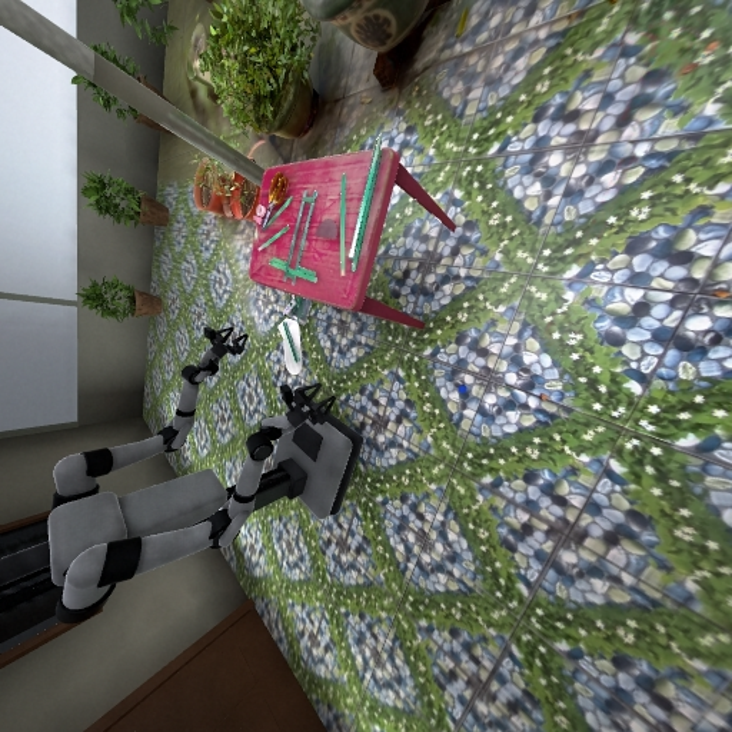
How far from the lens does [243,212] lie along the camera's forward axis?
5.315ft

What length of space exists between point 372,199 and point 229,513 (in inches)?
38.63

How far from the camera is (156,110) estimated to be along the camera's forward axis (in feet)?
3.158

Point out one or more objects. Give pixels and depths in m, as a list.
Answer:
- grey pole (22,19): 0.716 m

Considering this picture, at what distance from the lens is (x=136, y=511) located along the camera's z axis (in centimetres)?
77.0

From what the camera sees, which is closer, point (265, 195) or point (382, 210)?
point (382, 210)

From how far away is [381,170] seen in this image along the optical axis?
0.652m

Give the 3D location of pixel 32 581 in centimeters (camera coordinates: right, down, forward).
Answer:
(-86.4, 55.7, 64.6)

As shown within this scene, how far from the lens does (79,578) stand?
1.750ft

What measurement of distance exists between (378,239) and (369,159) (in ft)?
0.684

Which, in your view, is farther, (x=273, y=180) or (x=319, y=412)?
(x=273, y=180)

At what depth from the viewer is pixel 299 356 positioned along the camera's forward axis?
1583 millimetres

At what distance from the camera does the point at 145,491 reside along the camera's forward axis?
836 millimetres

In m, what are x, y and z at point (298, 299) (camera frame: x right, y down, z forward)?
(-0.436, -0.427, 1.605)

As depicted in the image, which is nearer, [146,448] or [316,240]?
[316,240]

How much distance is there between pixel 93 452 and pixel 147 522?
0.963ft

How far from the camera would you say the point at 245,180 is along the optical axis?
1.592 metres

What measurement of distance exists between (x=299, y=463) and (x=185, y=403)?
24.66 inches
